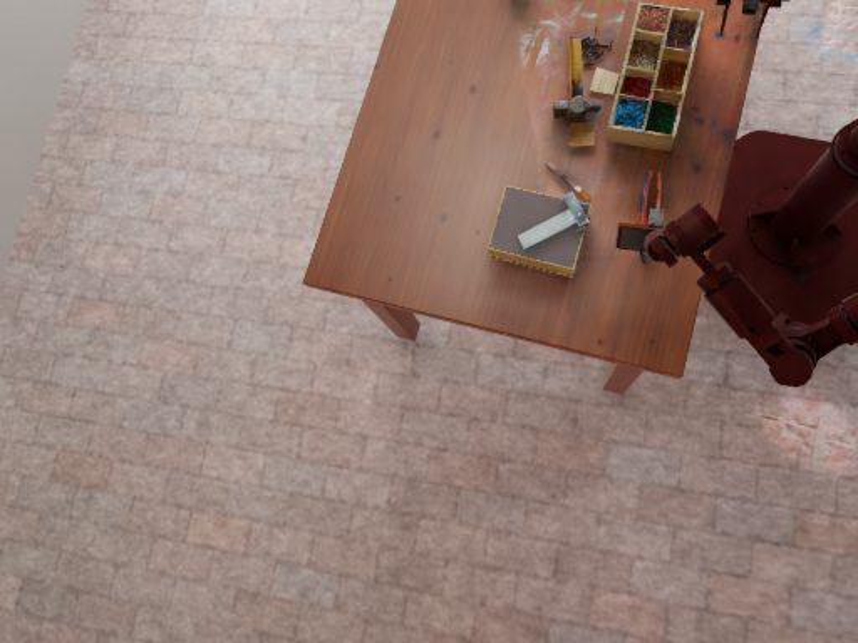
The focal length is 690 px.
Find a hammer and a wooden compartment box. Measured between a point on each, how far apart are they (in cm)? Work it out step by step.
Hammer: at (580, 104), depth: about 155.1 cm
Wooden compartment box: at (654, 143), depth: about 151.3 cm
Difference in the image plane: about 18.1 cm
Depth difference = 155.1 - 151.3 = 3.8 cm
Distance = sqrt(difference in the image plane^2 + depth difference^2) = sqrt(18.1^2 + 3.8^2) = 18.5 cm
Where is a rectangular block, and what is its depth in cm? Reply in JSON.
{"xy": [516, 218], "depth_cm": 149.2}
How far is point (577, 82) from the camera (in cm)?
157.3
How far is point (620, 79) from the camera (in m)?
1.521
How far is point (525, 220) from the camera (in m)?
1.488
